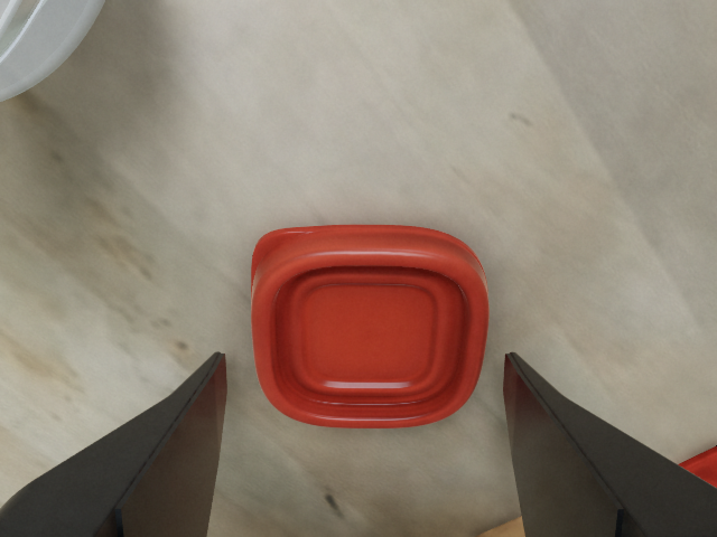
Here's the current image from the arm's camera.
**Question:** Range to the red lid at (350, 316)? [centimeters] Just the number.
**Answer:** 18.6

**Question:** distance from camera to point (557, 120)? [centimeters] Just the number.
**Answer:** 15.9

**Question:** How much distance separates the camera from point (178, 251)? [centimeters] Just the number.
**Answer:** 18.0

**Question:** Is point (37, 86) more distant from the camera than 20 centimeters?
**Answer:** no

